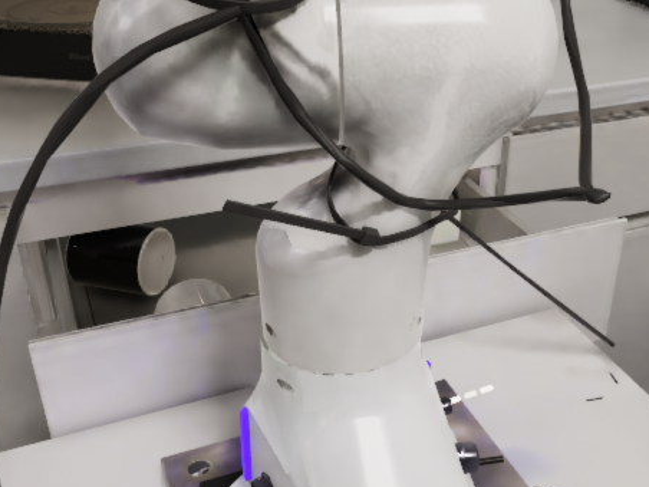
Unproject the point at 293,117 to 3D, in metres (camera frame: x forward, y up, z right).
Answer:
(0.437, 0.066, -0.015)

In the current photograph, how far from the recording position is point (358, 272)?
48.2 centimetres

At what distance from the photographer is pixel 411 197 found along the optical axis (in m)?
0.46

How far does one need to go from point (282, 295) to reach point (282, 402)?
0.271 feet

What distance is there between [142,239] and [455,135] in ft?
1.92

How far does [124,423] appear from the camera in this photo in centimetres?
73.5

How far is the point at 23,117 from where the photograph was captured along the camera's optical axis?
962mm

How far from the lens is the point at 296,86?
0.42m

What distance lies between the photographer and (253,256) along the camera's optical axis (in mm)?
1075

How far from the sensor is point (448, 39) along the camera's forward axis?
1.377 ft

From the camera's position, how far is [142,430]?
28.54 inches

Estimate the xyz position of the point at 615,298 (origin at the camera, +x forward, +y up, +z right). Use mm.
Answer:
(1274, -89, 472)

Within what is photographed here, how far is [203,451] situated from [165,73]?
1.183 feet

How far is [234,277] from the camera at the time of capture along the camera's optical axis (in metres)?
1.03

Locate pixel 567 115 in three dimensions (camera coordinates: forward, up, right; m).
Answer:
(1.100, 0.177, 0.337)
